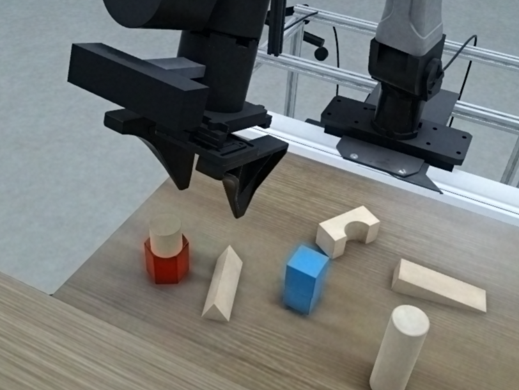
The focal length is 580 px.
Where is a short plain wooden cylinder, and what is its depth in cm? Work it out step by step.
Position in the image: (167, 225)
Edge pixels: (164, 214), (167, 257)
Apparent size = √((167 − 164)² + (257 − 214)²) = 43 px
True size ≈ 4.1 cm
Distance from the camera = focal length × true size ÷ apparent size = 580 × 4.1 ÷ 43 = 55.3 cm
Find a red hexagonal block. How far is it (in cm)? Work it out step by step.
Position in the image: (176, 268)
Edge pixels: (145, 262), (189, 258)
Apparent size = √((189 − 145)² + (262 − 258)²) = 44 px
True size ≈ 4.3 cm
Distance from the camera = focal length × true size ÷ apparent size = 580 × 4.3 ÷ 44 = 56.7 cm
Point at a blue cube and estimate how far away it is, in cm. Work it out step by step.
Position in the image: (304, 269)
Edge pixels: (296, 290), (315, 251)
Apparent size = √((315 − 296)² + (290 − 251)²) = 43 px
True size ≈ 4.0 cm
Distance from the camera = focal length × true size ÷ apparent size = 580 × 4.0 ÷ 43 = 54.0 cm
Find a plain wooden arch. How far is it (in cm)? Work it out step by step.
Position in the image: (358, 227)
Edge pixels: (317, 245), (377, 218)
Apparent size = √((377 − 317)² + (245 − 218)²) = 66 px
True size ≈ 7.0 cm
Distance from the camera = focal length × true size ÷ apparent size = 580 × 7.0 ÷ 66 = 61.5 cm
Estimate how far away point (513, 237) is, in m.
0.650
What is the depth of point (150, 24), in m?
0.340
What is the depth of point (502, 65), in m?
1.033
